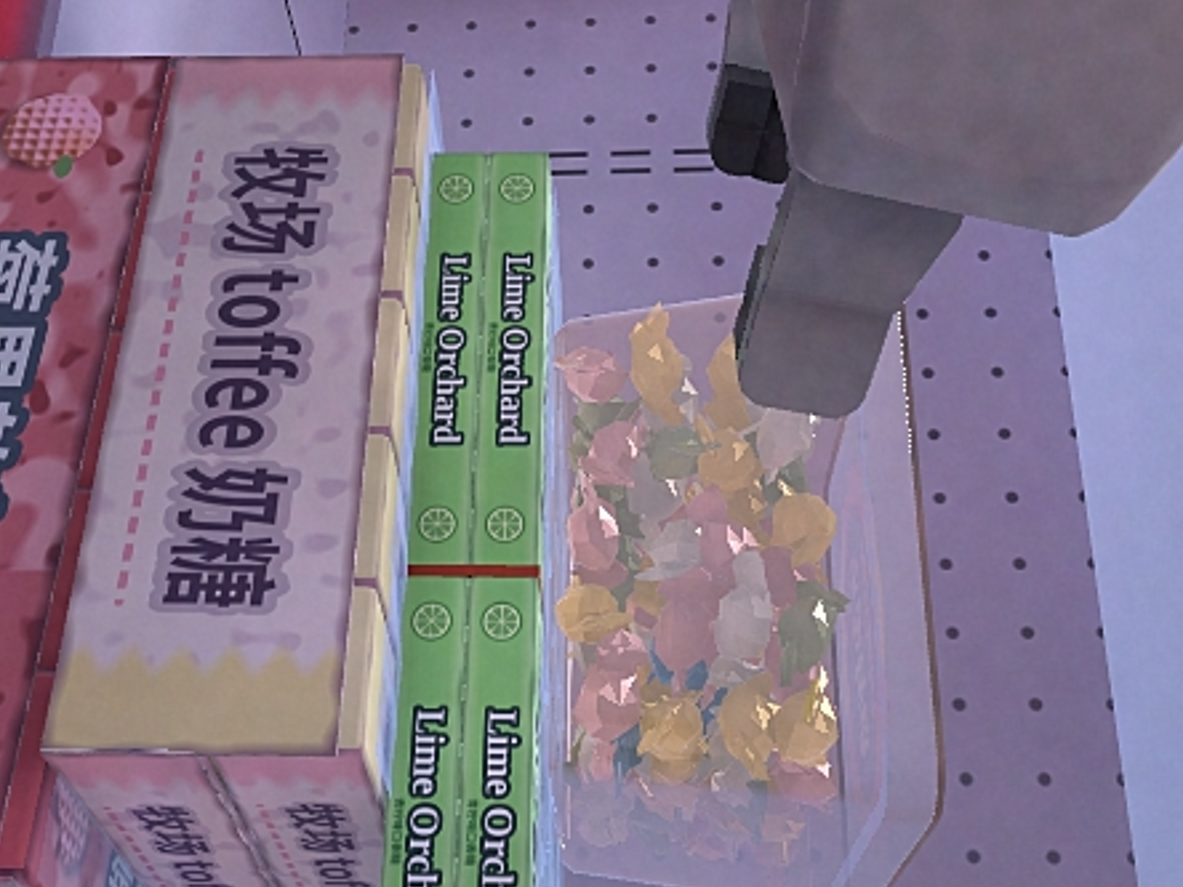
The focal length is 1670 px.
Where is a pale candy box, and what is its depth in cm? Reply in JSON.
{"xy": [222, 731], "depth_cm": 21.3}
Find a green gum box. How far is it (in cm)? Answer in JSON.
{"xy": [488, 717], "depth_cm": 23.2}
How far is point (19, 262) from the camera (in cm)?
26.8
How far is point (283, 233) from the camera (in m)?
0.258
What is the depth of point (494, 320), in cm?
26.2
